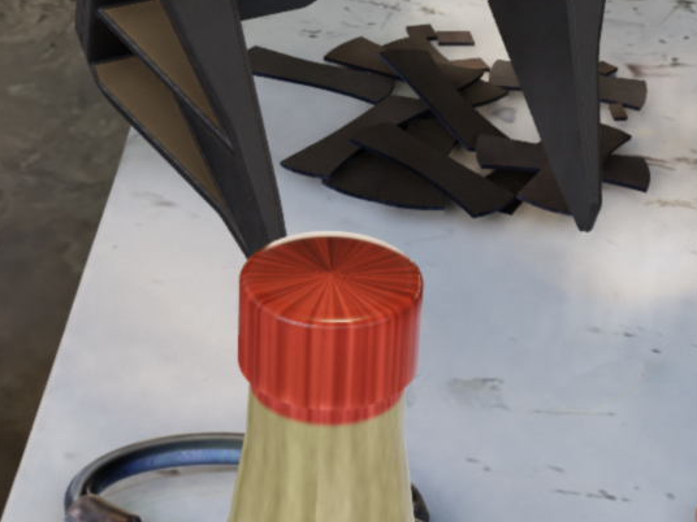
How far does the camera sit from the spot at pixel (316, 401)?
391mm
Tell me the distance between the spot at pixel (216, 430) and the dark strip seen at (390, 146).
168mm
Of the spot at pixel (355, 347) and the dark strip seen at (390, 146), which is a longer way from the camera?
the dark strip seen at (390, 146)
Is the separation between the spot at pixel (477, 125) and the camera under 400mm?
no
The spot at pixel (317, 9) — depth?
981mm
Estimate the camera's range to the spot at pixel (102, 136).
2045mm
